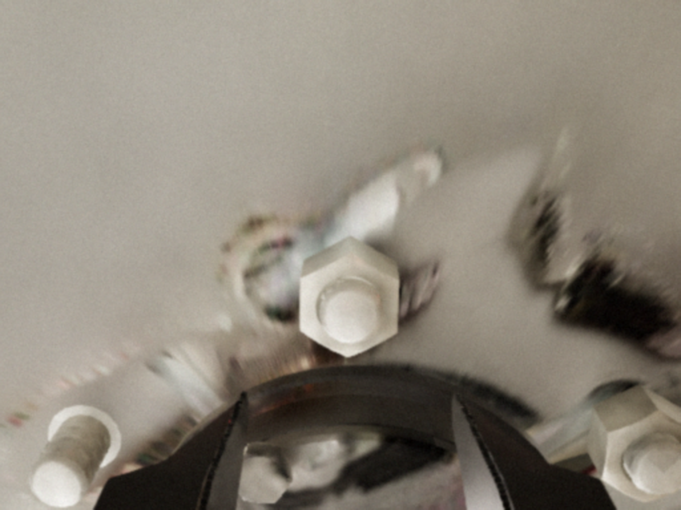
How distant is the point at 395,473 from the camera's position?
0.161m

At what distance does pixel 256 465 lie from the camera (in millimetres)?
155

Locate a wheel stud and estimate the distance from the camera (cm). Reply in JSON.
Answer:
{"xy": [69, 473], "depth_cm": 16.7}

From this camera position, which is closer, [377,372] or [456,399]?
[456,399]

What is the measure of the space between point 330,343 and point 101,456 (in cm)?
6.0

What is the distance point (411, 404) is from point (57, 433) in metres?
0.078

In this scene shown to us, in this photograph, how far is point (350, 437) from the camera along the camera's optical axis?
0.523ft

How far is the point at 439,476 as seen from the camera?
0.161 metres

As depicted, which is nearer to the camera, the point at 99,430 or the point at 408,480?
the point at 408,480

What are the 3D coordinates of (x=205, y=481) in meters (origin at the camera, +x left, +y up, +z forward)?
(0.015, -0.025, 0.090)

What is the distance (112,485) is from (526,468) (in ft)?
0.153

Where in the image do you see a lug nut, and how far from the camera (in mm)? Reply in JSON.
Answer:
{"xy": [330, 264], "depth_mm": 157}

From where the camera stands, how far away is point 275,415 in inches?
6.84

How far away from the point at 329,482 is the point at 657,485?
68mm

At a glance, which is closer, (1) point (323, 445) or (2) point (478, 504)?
(2) point (478, 504)

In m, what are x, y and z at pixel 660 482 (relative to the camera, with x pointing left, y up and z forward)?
(-0.066, -0.047, 0.166)

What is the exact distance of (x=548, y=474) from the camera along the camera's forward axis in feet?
0.297

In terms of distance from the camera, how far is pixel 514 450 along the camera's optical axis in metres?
0.098

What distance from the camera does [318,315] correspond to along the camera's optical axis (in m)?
0.161
